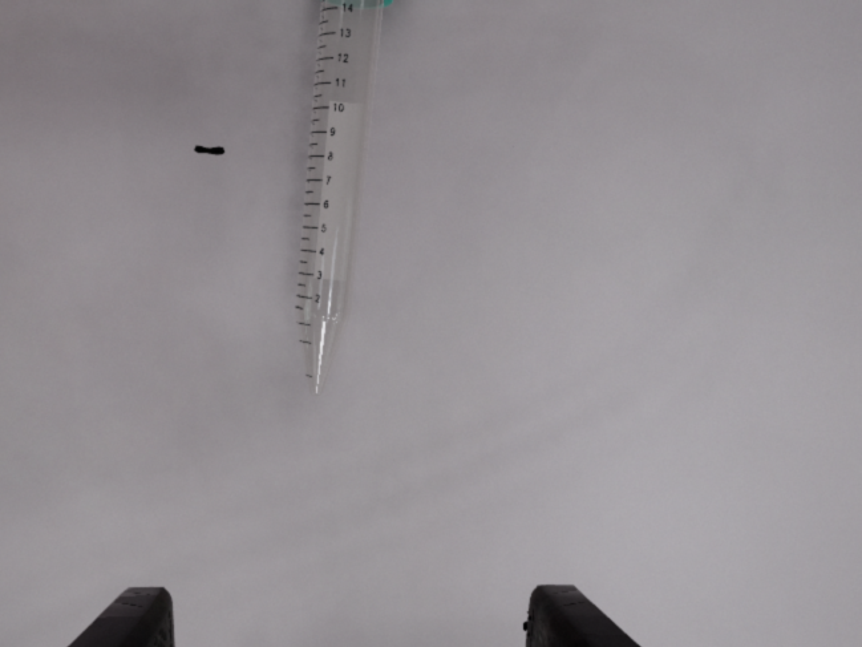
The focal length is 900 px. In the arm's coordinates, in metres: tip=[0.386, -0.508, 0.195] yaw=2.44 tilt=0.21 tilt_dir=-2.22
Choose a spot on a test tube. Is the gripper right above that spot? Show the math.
Test tube: at (330, 257)
Spot straight below the gripper: (349, 446)
Gap right in the image ≈ -0.005 m
Gap up in the image ≈ 0.054 m
Image right, in the arm's axes = (cos(yaw), sin(yaw)) = (cos(2.44), sin(2.44)) = (-0.764, 0.645)
Image up, in the arm's axes = (-sin(yaw), cos(yaw)) = (-0.645, -0.764)
Move = gap right · image right + gap up · image up = -0.005 · (-0.764, 0.645) + 0.054 · (-0.645, -0.764) = (-0.031, -0.044) m
New position = tip + move = (0.386, -0.508) + (-0.031, -0.044) = (0.355, -0.552) m
Distance to move = √((-0.031)² + (-0.044)²) = 0.054 m
Lined up (within 0.02 m)? 0.054 ≥ 0.02, so no
